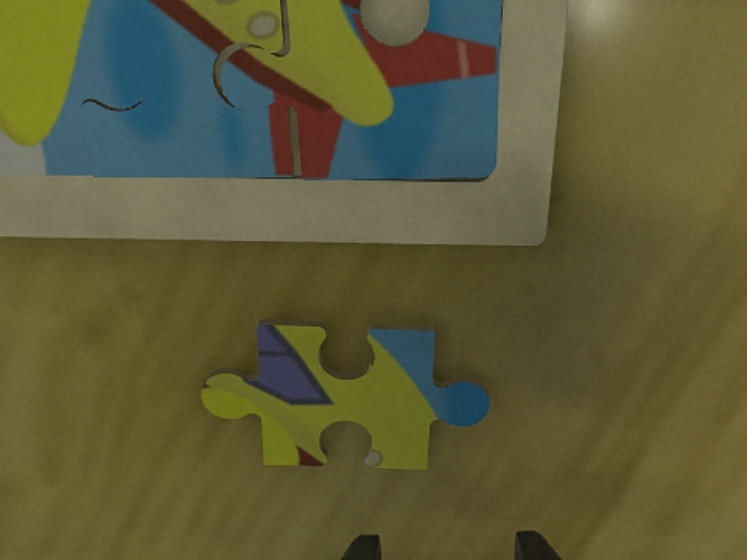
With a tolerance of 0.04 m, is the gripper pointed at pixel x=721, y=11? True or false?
false
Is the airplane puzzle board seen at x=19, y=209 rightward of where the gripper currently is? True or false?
false
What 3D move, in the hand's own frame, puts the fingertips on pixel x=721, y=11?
You'd move 0.041 m right, 0.067 m up and 0.041 m forward.
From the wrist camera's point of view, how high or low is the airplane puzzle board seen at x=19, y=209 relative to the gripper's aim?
Move 0.039 m up.
